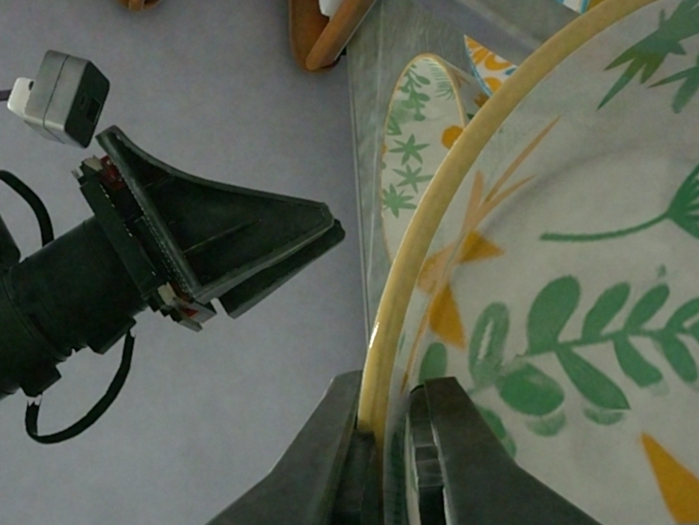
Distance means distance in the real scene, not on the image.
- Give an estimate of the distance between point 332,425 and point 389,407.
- 0.7 centimetres.
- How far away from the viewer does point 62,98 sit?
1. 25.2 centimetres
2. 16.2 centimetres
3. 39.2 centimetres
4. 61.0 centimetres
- 4.
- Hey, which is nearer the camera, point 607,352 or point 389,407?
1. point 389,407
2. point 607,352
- 1.
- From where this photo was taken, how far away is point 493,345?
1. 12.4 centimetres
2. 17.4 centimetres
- 2.
